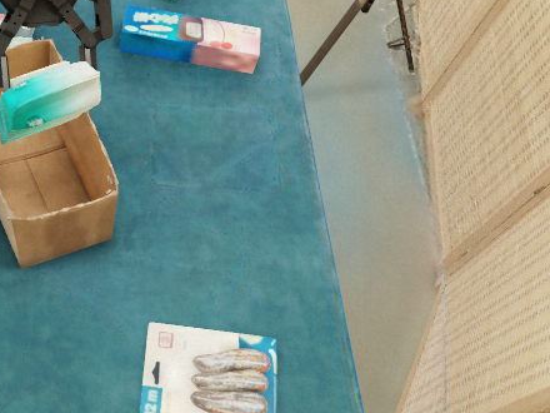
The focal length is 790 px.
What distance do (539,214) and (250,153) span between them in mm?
662

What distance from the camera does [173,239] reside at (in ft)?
3.43

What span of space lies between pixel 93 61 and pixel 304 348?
0.47 meters

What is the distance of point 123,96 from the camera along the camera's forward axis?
112.1 cm

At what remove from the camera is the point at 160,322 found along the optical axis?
39.11 inches

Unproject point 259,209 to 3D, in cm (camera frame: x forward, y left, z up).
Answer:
(109.8, 2.4, -0.3)

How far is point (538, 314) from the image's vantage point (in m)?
1.32

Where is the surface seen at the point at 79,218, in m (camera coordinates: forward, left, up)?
(0.915, 0.232, -0.015)

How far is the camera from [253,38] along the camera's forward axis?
116.5 cm

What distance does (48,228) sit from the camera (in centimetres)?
90.3

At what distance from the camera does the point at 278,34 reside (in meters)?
1.24

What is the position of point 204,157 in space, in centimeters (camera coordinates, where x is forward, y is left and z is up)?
(111.2, 10.1, 7.0)

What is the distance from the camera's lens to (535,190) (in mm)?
1599

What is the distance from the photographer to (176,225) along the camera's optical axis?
41.56 inches
